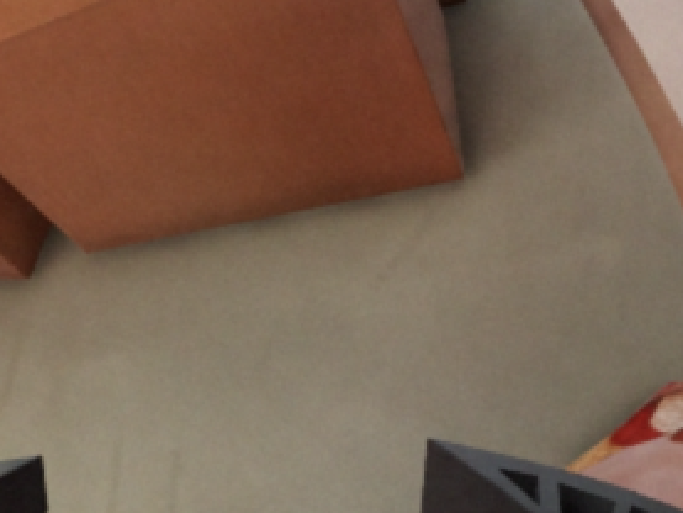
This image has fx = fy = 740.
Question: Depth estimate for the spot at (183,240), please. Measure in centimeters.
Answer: Somewhere near 36.6 cm.

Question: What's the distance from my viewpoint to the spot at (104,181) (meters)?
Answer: That's 0.329 m.

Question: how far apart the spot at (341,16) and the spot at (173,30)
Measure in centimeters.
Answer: Around 6.1 cm.

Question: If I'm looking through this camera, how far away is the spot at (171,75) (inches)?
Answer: Looks like 10.7 in.

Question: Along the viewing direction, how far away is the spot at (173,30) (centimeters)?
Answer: 25.4 cm or so.

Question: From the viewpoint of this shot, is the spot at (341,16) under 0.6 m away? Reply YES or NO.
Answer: YES

